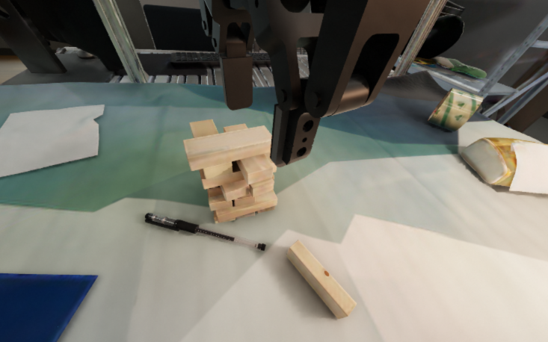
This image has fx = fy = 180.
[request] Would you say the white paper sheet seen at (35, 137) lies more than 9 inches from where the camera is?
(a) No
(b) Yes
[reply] b
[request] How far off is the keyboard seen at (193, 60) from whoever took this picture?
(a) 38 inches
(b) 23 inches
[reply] b
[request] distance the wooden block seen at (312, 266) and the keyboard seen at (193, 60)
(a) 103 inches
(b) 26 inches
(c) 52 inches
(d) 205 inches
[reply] b
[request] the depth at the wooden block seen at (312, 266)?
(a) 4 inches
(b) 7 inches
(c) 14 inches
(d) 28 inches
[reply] b
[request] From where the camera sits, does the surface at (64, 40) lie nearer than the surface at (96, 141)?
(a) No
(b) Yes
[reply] a
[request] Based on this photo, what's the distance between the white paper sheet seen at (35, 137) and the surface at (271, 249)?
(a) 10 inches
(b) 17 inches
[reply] b
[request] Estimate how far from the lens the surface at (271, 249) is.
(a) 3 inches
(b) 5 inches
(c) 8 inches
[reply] c
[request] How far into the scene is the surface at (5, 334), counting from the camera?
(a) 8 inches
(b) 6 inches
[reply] b
